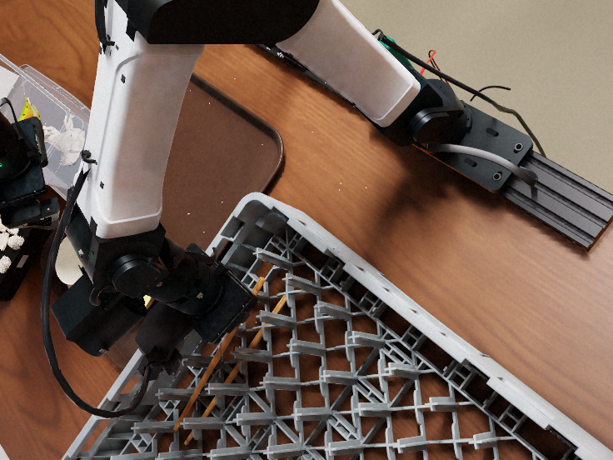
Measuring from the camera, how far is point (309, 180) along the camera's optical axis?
86.7 centimetres

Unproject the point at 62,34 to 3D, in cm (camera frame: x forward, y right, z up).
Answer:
(118.8, -44.7, 35.8)

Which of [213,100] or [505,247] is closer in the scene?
[505,247]

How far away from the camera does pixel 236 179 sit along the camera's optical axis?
0.92 metres

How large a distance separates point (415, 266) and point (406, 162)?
13.1cm

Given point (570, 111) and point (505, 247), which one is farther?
point (570, 111)

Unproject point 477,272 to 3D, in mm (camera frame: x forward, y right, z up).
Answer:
(734, 192, -48)

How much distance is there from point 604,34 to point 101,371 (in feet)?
4.24

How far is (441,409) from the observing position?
0.65m

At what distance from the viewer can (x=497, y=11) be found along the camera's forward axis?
1.63 m

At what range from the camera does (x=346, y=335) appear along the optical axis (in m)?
0.76

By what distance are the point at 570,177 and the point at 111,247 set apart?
475 millimetres

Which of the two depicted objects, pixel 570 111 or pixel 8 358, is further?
pixel 570 111

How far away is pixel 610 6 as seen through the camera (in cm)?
149.9

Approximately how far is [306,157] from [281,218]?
0.11m

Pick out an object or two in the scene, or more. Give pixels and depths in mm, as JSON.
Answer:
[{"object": "grey dishwasher rack", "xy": [258, 227], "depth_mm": 840}, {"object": "wooden chopstick", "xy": [196, 393], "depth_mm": 803}]

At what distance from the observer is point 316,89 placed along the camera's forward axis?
89.6 centimetres

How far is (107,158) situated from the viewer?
1.532ft
